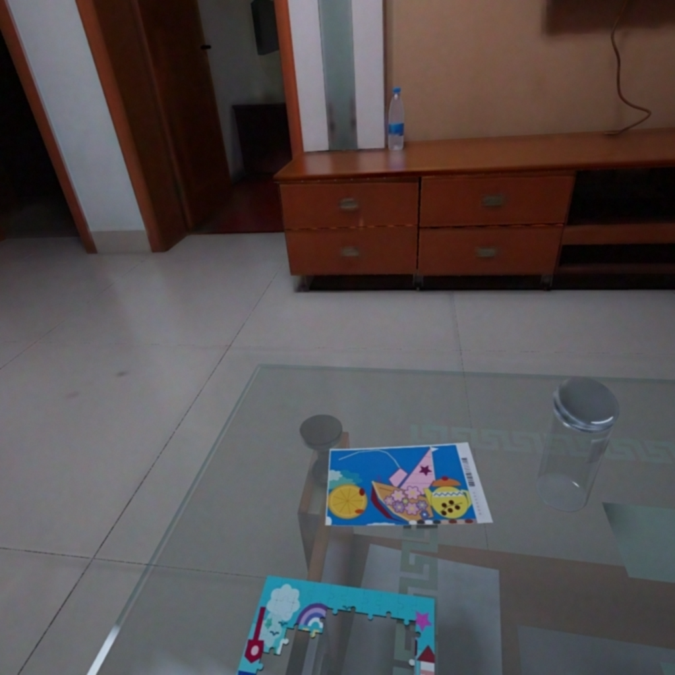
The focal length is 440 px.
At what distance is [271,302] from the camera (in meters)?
1.851

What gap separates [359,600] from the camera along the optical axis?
390 mm

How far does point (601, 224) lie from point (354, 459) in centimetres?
147.4

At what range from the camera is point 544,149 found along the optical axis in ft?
5.516

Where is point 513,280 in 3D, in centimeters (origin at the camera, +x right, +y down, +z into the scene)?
(72.5, -23.4, 182.4)

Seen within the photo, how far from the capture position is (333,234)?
5.623 feet

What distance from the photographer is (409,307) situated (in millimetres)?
1718

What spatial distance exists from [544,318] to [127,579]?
4.745ft

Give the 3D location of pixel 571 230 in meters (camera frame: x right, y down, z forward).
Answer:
(0.832, -0.381, 1.579)

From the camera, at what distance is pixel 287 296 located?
1881 mm

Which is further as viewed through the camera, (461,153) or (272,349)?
(461,153)

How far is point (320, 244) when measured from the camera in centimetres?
174.4

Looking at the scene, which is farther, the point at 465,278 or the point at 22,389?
the point at 465,278

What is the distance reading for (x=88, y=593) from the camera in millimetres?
857

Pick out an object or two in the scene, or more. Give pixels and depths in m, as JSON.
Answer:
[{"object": "blue picture card", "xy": [385, 485], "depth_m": 0.493}, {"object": "clear jar", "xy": [567, 447], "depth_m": 0.407}]

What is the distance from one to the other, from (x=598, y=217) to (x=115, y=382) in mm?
1781

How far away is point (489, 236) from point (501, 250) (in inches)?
2.77

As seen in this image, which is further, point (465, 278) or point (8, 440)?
point (465, 278)
